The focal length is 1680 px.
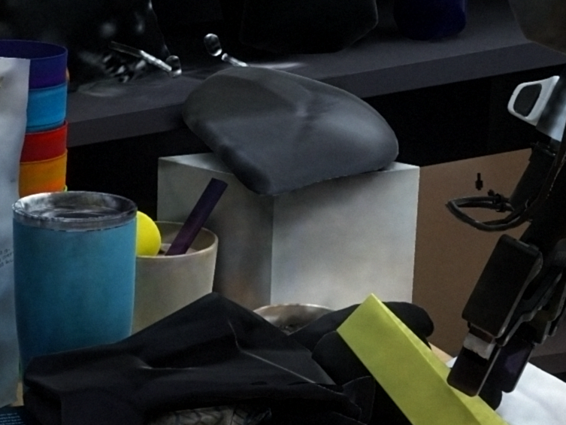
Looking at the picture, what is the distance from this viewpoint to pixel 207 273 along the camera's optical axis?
1324 millimetres

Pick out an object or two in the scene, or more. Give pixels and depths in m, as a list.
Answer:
- dark purple stick (181,238): 1.334 m

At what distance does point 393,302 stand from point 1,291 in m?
0.292

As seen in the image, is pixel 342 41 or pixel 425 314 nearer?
pixel 425 314

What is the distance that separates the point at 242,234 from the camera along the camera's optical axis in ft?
4.616

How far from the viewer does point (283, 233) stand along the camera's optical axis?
1.393 m

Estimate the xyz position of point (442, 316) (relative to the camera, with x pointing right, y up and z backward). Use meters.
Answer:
(0.201, -0.131, -2.120)

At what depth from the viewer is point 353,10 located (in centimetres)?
199.3

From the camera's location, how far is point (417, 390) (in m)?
1.112

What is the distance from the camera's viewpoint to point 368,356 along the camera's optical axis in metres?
1.137

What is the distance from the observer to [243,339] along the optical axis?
1.157m

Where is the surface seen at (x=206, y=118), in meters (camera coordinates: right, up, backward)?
(-0.066, 0.081, -1.454)

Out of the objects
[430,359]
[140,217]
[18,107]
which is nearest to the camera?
[430,359]

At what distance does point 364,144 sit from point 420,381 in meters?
0.357

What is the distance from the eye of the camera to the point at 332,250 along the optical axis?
56.10 inches

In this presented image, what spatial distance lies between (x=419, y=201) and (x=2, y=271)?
0.902 metres

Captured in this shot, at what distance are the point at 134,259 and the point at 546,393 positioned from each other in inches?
12.78

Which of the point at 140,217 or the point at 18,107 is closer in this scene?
the point at 18,107
